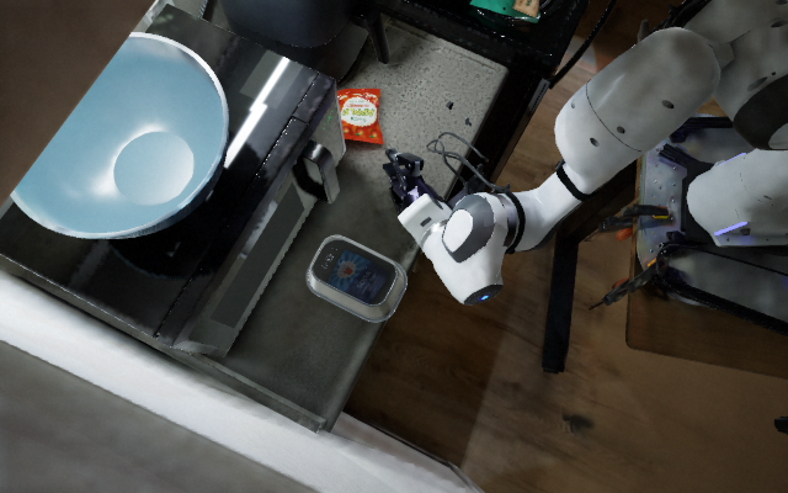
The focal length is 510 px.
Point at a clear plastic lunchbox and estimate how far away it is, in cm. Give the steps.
Location: (347, 261)
Edges: (312, 256), (400, 300)
Span in pixels = sqrt((400 - 312)^2 + (300 - 256)^2) = 98 px
Physical span: about 19.3 cm
Distance = focal length * physical span / span in pixels = 510 * 19.3 / 98 = 100.4 cm
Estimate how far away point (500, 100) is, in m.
1.29
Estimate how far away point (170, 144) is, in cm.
78.7
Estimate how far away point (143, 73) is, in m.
0.75
